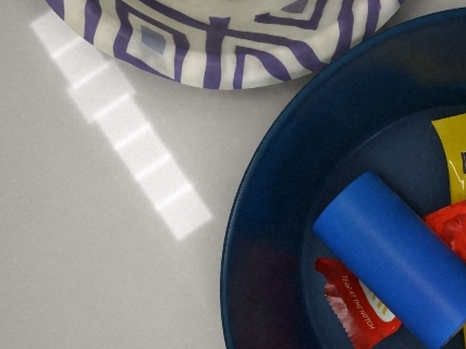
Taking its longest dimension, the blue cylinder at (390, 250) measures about 60 millimeters.
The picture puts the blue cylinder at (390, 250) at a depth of 429 millimeters.
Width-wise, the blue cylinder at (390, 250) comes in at 30 millimeters.
